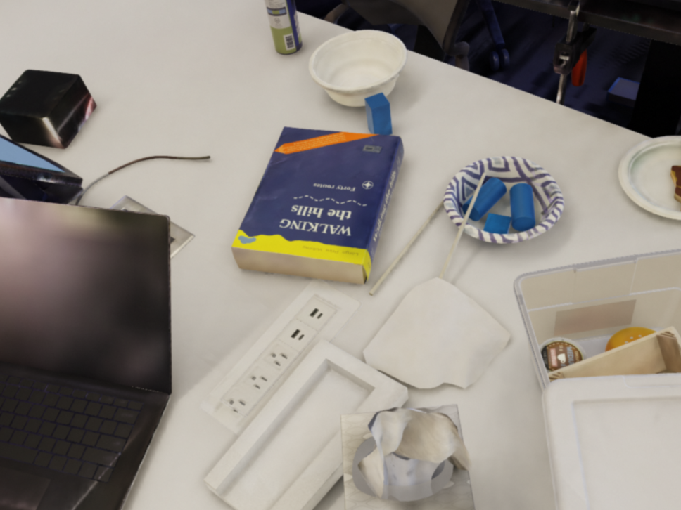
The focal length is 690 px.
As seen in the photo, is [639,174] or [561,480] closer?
[561,480]

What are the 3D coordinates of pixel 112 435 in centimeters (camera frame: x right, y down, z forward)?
(-26.7, 21.2, 79.3)

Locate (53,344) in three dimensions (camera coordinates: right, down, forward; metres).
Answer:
(-0.361, 0.113, 0.851)

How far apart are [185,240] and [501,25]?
6.078ft

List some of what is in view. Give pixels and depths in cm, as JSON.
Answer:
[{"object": "laptop", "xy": [75, 425], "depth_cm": 80.7}, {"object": "white rectangular tray", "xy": [269, 462], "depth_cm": 75.4}, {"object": "blue book", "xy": [338, 222], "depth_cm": 91.7}, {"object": "black tablet", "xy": [22, 181], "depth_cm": 103.3}]

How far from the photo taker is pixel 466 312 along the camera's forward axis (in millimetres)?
835

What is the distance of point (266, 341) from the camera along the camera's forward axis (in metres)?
0.867

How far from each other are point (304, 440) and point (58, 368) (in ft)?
1.108

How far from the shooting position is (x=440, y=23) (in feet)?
4.522

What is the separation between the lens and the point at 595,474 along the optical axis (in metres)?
0.595

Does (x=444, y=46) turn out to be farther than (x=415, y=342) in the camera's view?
Yes

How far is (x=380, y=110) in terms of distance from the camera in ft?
3.415

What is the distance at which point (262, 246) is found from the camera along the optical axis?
904 millimetres

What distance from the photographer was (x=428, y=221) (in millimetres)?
954

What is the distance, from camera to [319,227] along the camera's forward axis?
915 millimetres

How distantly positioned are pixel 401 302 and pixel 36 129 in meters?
0.702

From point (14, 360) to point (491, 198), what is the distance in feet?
2.165

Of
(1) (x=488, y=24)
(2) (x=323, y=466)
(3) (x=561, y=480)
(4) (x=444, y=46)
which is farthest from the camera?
(1) (x=488, y=24)
